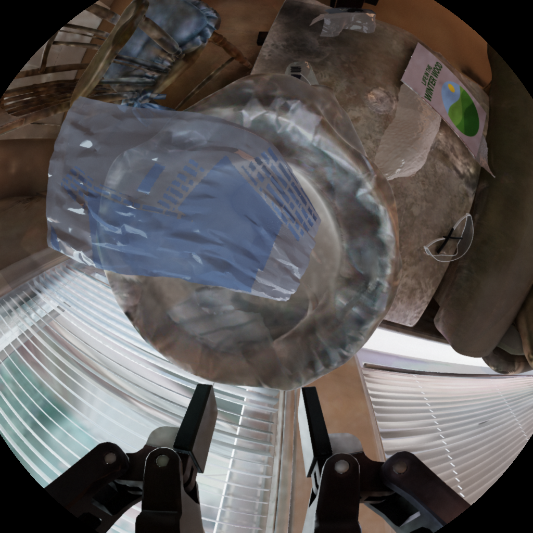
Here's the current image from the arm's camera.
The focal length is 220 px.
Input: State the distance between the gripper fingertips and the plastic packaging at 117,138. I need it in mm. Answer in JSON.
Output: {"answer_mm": 152}
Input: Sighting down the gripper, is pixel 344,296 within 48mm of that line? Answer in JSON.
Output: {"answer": false}
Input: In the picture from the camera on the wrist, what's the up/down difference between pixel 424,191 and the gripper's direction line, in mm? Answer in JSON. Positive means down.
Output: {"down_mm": -156}
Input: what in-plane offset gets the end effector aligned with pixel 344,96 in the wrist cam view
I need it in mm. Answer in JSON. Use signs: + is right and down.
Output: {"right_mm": 144, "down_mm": -318}
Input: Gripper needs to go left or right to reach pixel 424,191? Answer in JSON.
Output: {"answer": "right"}
